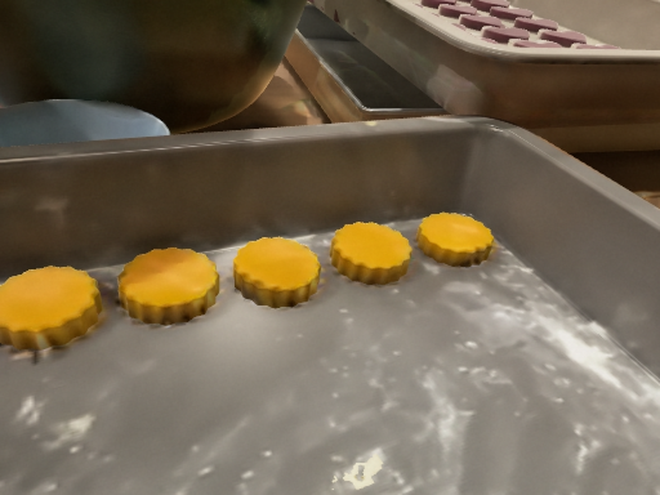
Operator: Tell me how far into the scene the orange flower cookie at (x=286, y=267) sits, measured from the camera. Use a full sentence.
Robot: The distance from the camera to the orange flower cookie at (x=286, y=267) is 21.5cm.
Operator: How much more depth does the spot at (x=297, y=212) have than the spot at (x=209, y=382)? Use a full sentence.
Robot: Seen from the camera, the spot at (x=297, y=212) lies further off than the spot at (x=209, y=382) by about 7.0cm.
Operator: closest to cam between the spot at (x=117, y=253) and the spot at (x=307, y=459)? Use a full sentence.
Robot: Between the spot at (x=117, y=253) and the spot at (x=307, y=459), the lens is nearest to the spot at (x=307, y=459).
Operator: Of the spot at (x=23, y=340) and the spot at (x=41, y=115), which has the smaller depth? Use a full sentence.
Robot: Looking at the spot at (x=23, y=340) and the spot at (x=41, y=115), what sits nearer the lens is the spot at (x=23, y=340).
